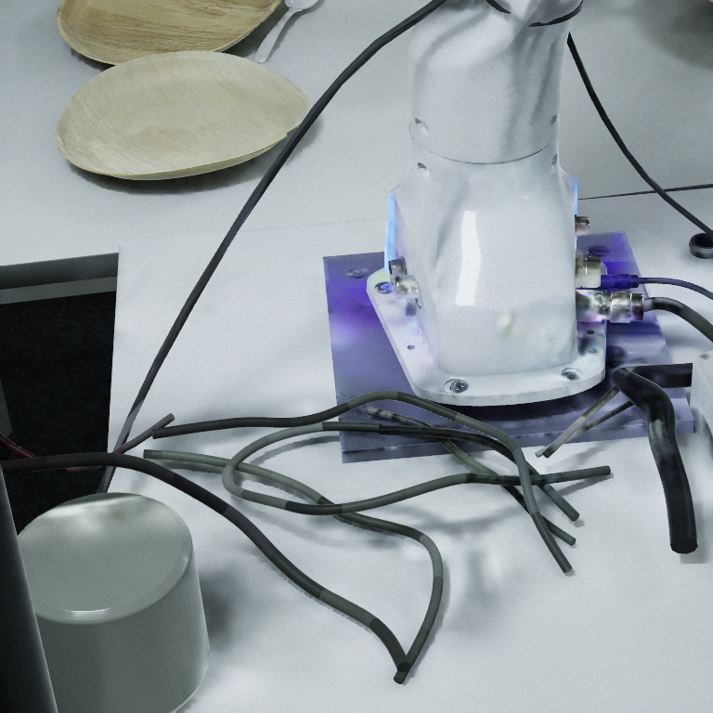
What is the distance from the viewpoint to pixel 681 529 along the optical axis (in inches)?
42.54

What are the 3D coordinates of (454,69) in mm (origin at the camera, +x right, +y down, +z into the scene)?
(67, -198, 1145)

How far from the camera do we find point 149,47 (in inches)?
69.60

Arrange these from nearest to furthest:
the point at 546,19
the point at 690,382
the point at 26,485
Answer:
the point at 546,19, the point at 690,382, the point at 26,485

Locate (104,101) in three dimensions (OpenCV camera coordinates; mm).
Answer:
(-251, -254, 1656)

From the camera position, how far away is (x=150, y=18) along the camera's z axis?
1825mm

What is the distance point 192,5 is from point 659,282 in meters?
0.777

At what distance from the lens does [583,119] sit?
5.293 feet

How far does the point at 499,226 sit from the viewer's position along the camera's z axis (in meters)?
1.189

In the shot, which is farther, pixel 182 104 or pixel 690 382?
pixel 182 104

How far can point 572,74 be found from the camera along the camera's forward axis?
1.685 metres

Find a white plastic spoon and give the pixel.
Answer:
[263,53]

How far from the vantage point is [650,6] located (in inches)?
70.87

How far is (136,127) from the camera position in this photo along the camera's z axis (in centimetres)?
163.2

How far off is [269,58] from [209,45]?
0.224ft

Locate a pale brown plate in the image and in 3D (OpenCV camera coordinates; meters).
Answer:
(132, 99), at (-0.225, -0.257, 1.665)

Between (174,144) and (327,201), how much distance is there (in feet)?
0.607

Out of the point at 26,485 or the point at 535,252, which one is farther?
the point at 26,485

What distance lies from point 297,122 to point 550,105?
449 mm
